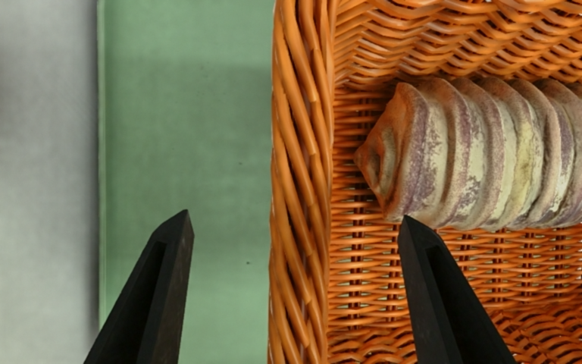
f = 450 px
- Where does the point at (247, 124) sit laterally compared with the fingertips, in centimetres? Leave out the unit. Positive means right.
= -3
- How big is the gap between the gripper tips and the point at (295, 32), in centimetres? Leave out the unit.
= 5
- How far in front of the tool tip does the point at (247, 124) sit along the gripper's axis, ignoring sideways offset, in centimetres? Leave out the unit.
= 16
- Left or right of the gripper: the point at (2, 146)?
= left
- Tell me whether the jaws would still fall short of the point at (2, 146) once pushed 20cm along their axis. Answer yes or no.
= no
